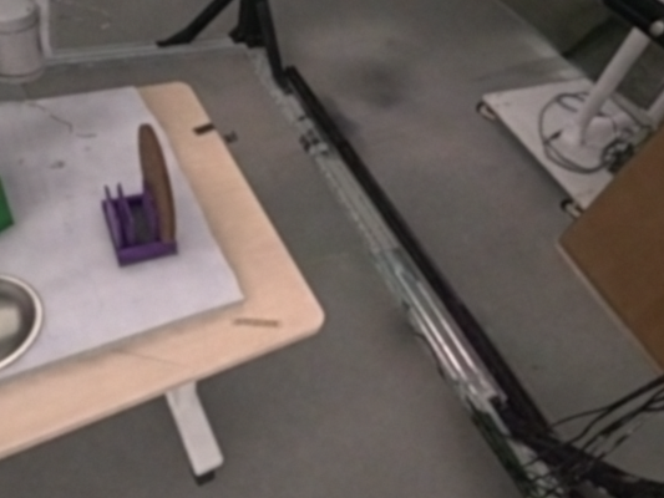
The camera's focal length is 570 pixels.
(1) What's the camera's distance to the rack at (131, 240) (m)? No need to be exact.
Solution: 0.8
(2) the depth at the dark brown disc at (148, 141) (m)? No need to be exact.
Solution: 0.7
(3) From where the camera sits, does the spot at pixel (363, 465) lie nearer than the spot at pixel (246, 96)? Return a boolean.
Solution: True
